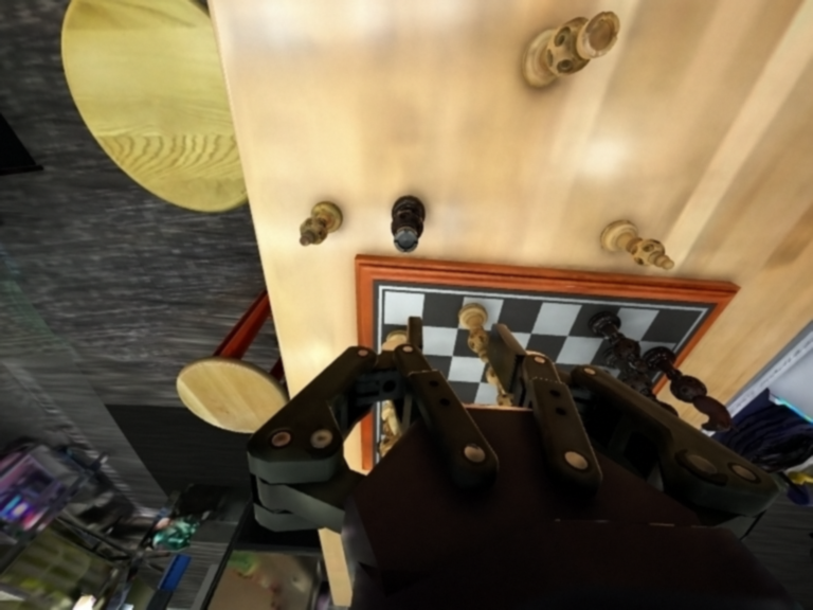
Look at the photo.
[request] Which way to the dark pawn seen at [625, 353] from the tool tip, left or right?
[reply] right
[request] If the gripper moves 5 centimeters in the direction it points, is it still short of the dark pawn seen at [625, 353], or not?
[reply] yes
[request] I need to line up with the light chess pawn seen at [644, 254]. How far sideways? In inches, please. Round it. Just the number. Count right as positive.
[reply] +6
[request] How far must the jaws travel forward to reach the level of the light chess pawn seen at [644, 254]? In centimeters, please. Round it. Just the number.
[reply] 7
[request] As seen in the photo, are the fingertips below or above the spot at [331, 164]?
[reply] below
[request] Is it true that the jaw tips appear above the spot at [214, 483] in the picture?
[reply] yes
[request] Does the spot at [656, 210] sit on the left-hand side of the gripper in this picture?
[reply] no
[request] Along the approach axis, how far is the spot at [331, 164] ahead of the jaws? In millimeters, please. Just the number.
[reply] 118
